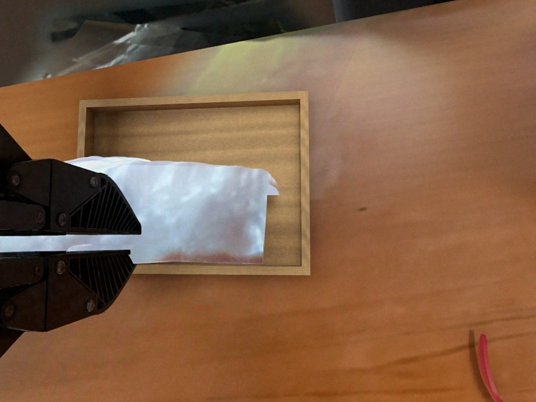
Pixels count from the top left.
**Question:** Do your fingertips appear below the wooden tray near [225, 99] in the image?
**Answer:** Yes.

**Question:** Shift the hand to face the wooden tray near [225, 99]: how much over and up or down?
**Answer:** Right: 16 mm, up: 147 mm.

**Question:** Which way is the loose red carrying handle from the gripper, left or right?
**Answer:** Right.

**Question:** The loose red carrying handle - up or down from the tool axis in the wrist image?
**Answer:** Down.

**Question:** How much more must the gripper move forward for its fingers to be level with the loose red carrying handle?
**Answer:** 171 mm.

